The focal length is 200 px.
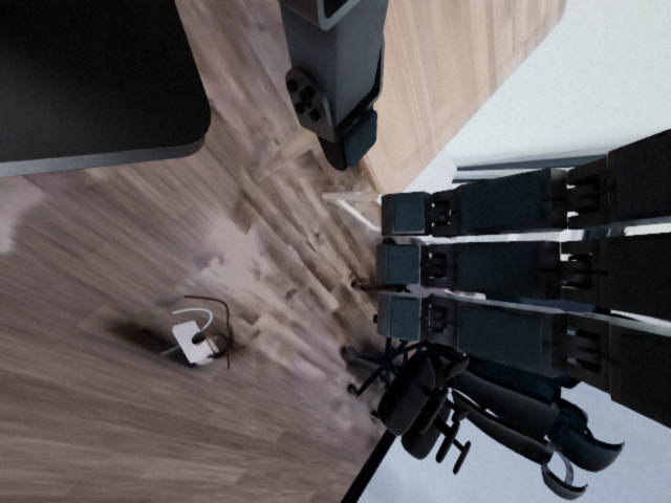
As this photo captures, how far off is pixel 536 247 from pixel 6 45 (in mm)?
675

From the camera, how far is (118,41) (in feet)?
1.165

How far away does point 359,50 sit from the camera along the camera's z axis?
65 mm

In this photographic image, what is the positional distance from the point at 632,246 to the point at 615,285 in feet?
0.045

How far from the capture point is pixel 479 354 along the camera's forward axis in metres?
0.100

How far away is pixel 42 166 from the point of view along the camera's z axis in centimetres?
44.1

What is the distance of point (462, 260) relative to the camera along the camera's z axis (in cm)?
10.8

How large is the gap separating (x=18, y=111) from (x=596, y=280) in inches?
26.59

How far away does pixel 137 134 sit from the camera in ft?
1.288

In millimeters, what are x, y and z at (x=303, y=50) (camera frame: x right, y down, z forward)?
(-10, -61, 62)

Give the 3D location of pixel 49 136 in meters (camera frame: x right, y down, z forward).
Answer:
(-0.469, -0.189, 0.336)

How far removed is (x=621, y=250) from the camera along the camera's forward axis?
7.0 cm

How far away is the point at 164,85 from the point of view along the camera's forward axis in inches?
15.66

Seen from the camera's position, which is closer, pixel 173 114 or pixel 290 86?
pixel 290 86

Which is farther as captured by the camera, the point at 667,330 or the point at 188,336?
the point at 188,336

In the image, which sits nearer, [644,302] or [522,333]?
[644,302]

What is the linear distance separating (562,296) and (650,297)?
31mm

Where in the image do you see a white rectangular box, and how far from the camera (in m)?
[191,342], 0.864 m
